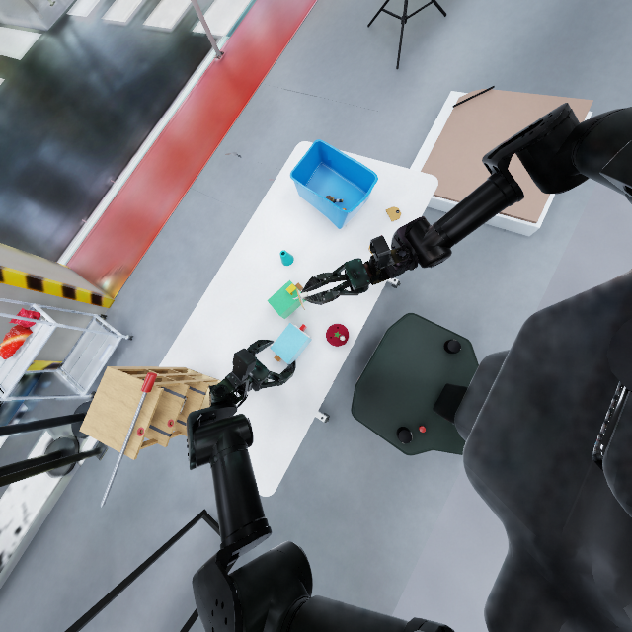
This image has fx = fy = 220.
Q1. How much distance separates the camera from the rod at pixel (x=146, y=387)? Measure in metres.
A1. 0.519

Q2. How much distance separates the camera from the blue bin at pixel (x=342, y=169)? Measure in metres.
A2. 0.842

Q3. How much distance separates the camera from the blue box at pixel (x=295, y=346)? Measure in metres.
A3. 0.702

Q4. How much distance separates the camera from the wooden slatted structure at pixel (x=152, y=424)? Measure in metres.
A4. 0.607

Q5. How much distance separates the camera from pixel (x=189, y=396)? Measure in metres.
A5. 0.695

Q6. How much distance separates the camera from pixel (x=408, y=543)? Measure in metres.
A6. 1.201

Q7. Looking at this photo, what's the depth of pixel (x=386, y=425)? Measure in metres.
A7. 1.065

